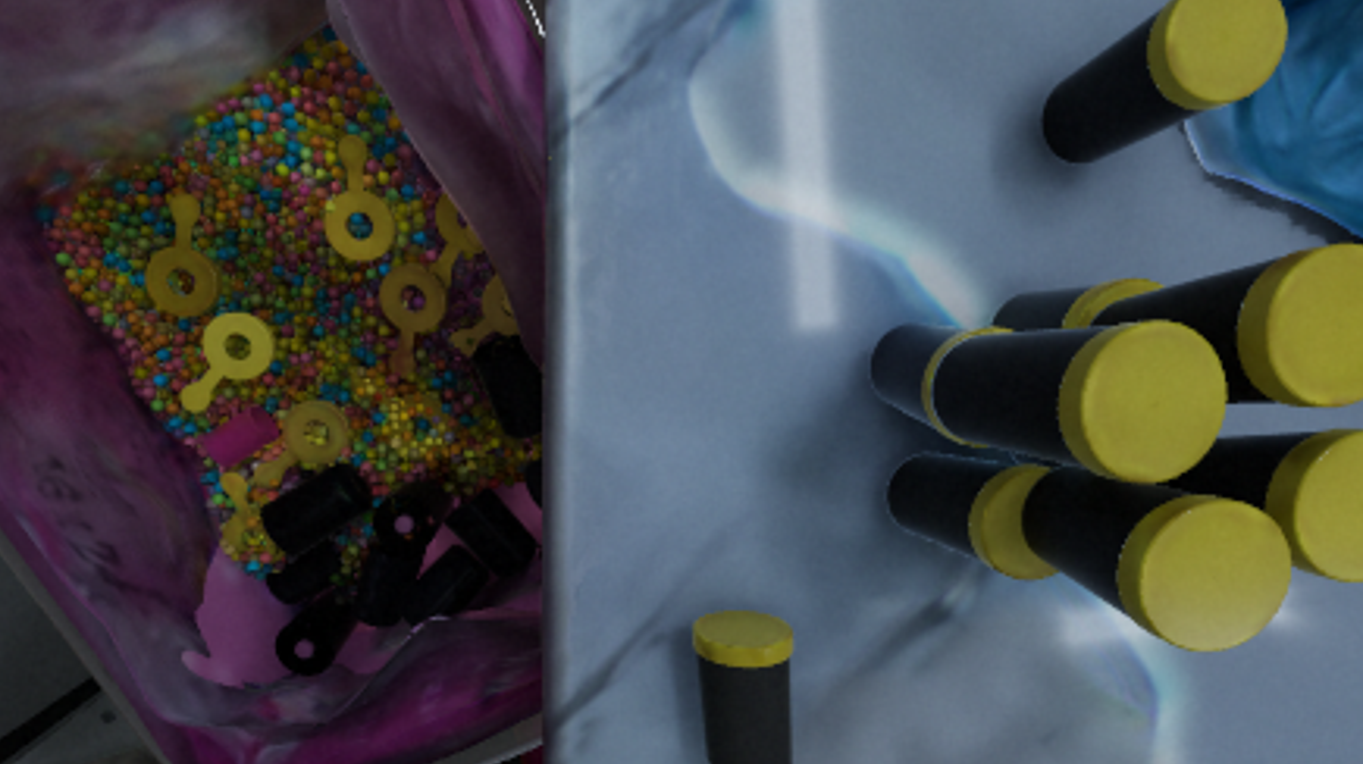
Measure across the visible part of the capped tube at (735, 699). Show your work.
Physical size ≈ 2.8 cm
Opposite edges: (698, 699), (789, 699)
Size in the image = 789 − 698 = 91 px
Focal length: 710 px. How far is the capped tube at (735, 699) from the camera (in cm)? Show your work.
Distance from the camera = focal length × physical size ÷ size in the image = 710 × 2.8 ÷ 91 = 21.8 cm
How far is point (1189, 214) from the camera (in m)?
0.239
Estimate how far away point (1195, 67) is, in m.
0.182
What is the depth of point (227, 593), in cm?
35.5
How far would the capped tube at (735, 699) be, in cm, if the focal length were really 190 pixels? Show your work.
Distance from the camera = focal length × physical size ÷ size in the image = 190 × 2.8 ÷ 91 = 5.8 cm
